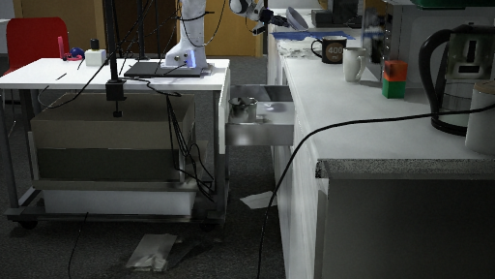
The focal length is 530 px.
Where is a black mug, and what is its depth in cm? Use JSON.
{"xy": [334, 46], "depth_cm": 193.3}
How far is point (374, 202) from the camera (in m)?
1.096
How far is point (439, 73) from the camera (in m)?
1.230
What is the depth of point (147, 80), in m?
2.303
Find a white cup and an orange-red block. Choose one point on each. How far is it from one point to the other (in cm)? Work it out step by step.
White cup: at (354, 65), depth: about 166.0 cm
Orange-red block: at (399, 69), depth: about 148.2 cm
Offset in the image plane: about 9.7 cm
Depth offset = 166.0 - 148.2 = 17.8 cm
Straight-line distance = sqrt(offset in the image plane^2 + depth offset^2) = sqrt(9.7^2 + 17.8^2) = 20.3 cm
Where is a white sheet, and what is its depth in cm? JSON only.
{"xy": [254, 201], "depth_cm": 289.0}
